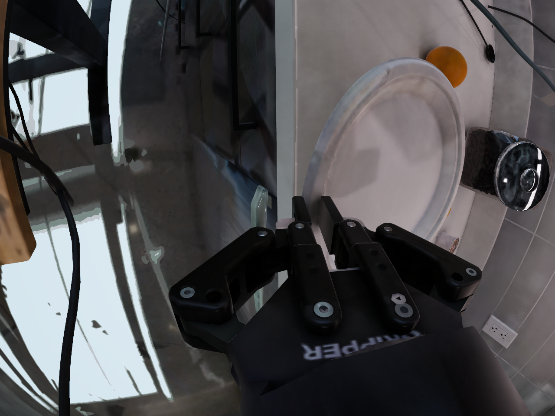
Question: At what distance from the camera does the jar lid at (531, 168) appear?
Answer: 0.289 meters.

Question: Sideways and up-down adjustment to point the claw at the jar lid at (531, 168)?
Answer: Right: 0.413 meters; up: 0.009 meters.

